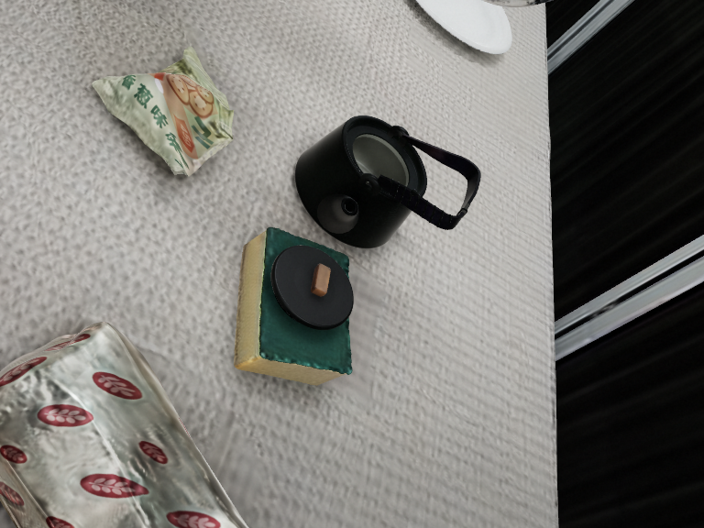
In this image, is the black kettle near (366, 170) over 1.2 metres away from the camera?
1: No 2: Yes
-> 1: No
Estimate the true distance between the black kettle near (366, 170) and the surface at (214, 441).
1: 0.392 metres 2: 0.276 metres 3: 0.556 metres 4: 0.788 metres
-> 2: 0.276 metres
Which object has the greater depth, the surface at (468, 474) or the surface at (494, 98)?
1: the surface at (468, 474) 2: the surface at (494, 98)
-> 2: the surface at (494, 98)
